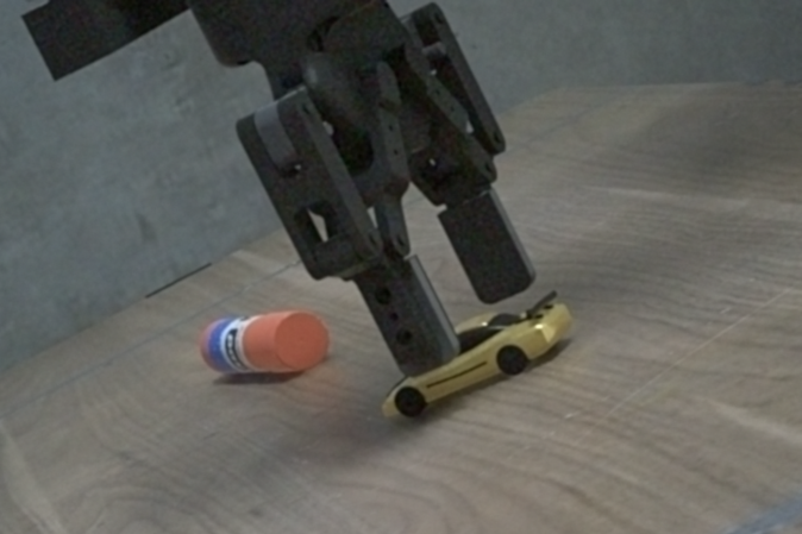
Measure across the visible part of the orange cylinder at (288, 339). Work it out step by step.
Actual size ≈ 2.4 cm
Edge pixels: (286, 311), (291, 370)
Apparent size = sqrt((291 - 286)^2 + (370 - 311)^2) = 59 px
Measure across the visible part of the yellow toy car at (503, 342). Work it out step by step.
Actual size ≈ 6.8 cm
Edge pixels: (392, 388), (569, 316)
Apparent size = sqrt((569 - 392)^2 + (388 - 316)^2) = 191 px
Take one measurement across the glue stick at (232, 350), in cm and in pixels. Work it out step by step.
Actual size ≈ 2.4 cm
Edge pixels: (231, 318), (234, 373)
Apparent size = sqrt((234 - 231)^2 + (373 - 318)^2) = 55 px
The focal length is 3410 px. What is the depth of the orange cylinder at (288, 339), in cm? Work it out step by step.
Depth = focal length * actual size / apparent size = 3410 * 2.4 / 59 = 138.7 cm
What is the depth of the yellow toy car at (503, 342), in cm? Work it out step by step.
Depth = focal length * actual size / apparent size = 3410 * 6.8 / 191 = 121.4 cm
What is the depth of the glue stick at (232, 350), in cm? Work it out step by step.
Depth = focal length * actual size / apparent size = 3410 * 2.4 / 55 = 148.8 cm
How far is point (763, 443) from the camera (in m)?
0.879
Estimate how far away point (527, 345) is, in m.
1.150
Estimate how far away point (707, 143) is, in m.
1.482
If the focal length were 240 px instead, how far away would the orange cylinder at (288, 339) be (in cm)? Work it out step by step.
Depth = focal length * actual size / apparent size = 240 * 2.4 / 59 = 9.8 cm
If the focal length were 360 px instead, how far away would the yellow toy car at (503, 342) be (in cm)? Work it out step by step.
Depth = focal length * actual size / apparent size = 360 * 6.8 / 191 = 12.8 cm
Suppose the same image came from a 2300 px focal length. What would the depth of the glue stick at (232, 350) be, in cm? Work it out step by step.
Depth = focal length * actual size / apparent size = 2300 * 2.4 / 55 = 100.4 cm
